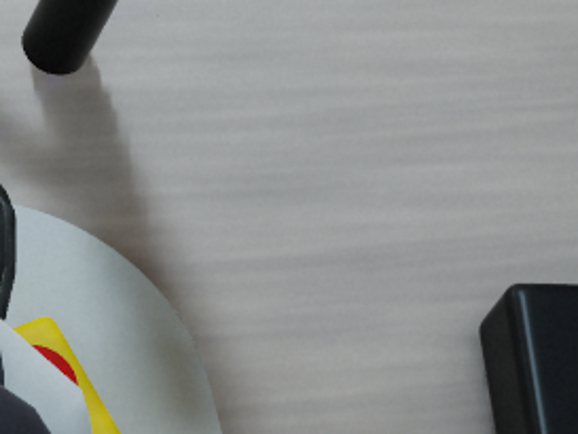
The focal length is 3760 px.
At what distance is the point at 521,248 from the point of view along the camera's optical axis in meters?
1.952

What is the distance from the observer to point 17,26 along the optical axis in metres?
1.923

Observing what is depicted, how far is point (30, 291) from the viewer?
6.045ft

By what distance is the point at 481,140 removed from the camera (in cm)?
197.7

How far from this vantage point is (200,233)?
6.222 ft

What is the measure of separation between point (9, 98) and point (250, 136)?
12.7 centimetres

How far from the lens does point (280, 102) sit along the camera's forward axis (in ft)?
6.396

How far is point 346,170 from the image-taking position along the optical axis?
1.942 m

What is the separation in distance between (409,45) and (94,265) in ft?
0.777

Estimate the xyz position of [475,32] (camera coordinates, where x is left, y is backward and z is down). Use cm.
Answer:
(-9.9, -201.0, -9.8)

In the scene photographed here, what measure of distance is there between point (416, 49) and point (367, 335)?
17.8 cm

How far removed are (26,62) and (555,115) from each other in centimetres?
28.9

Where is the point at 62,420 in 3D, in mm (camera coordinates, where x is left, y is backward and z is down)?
(80, -1333, 72)

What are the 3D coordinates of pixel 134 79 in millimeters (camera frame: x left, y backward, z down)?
(79, -1929, -70)

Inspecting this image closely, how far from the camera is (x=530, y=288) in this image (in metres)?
1.878

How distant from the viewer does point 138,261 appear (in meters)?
1.878
